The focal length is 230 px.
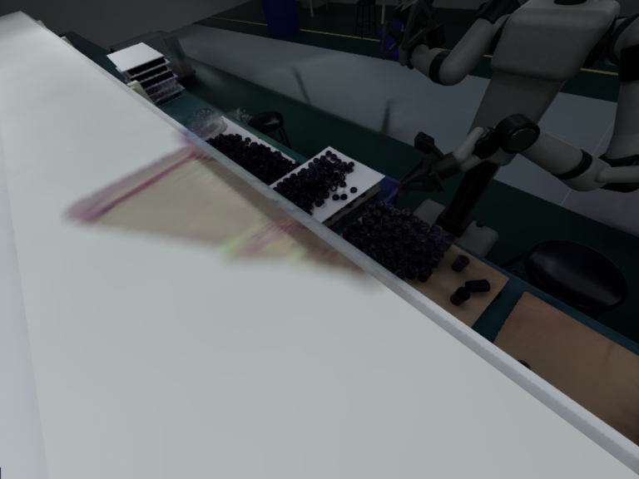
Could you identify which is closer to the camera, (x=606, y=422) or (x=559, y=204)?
(x=606, y=422)

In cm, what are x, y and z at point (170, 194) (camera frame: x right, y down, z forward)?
(-31.8, -9.6, 48.2)

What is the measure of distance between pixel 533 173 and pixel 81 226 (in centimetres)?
255.3

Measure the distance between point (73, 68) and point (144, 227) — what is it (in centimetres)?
145.1

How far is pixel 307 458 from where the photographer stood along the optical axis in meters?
0.224

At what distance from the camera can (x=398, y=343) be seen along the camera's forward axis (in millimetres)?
269

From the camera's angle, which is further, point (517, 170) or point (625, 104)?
point (517, 170)

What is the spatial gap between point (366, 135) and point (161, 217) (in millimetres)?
2278

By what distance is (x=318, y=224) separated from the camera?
1.360 feet

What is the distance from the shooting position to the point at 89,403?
27.8 cm

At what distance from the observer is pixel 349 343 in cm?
27.6

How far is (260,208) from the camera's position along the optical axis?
0.423 m

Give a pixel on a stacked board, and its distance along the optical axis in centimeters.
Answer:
(136,61), 149.0 centimeters

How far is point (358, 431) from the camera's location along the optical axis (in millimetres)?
230

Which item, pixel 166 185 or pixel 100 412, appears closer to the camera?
pixel 100 412

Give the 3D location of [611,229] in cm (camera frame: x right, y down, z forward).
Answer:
(183.9, -6.5, 142.5)

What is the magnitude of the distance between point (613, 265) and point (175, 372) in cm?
146.1

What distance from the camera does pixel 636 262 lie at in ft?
4.254
